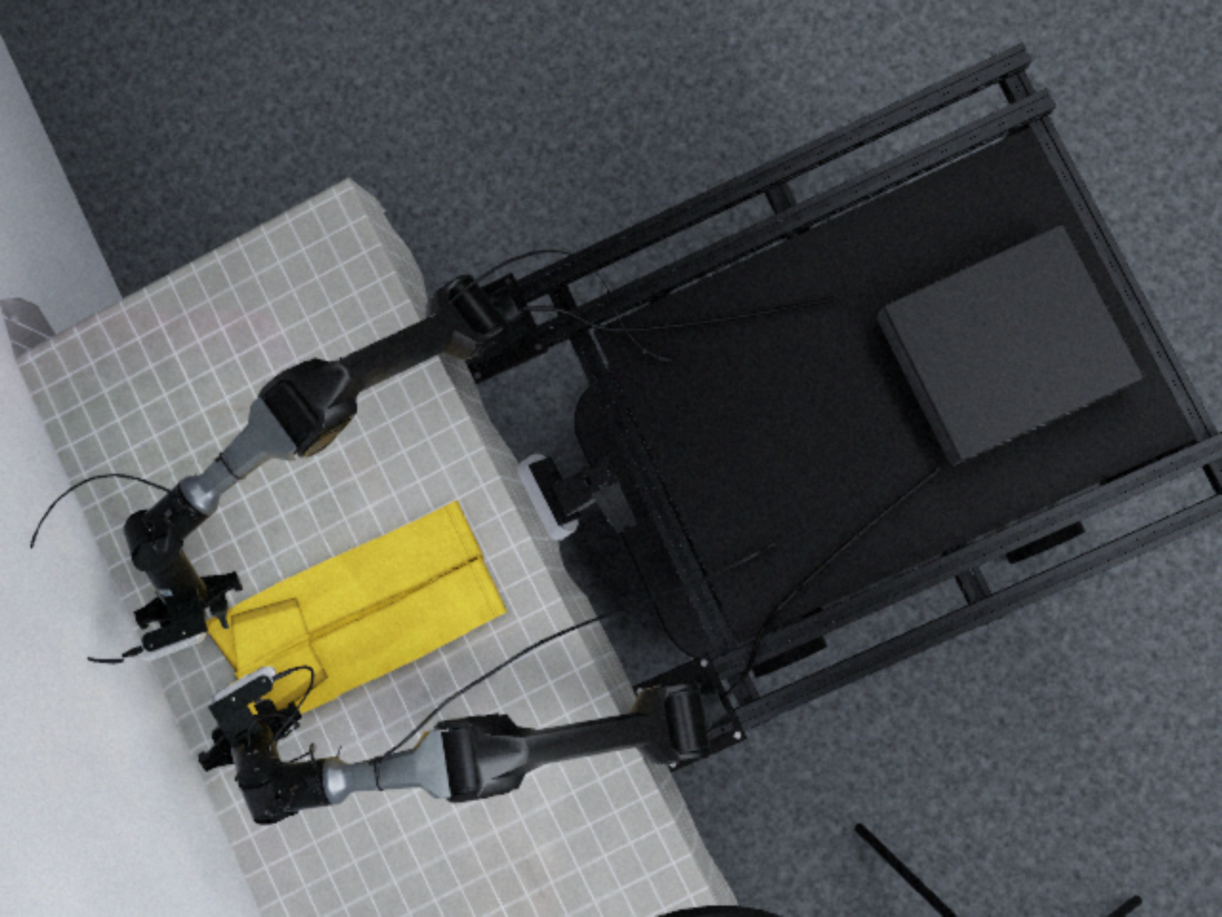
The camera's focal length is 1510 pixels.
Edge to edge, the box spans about 1 ft.
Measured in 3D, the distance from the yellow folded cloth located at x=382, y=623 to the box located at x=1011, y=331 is 3 ft.
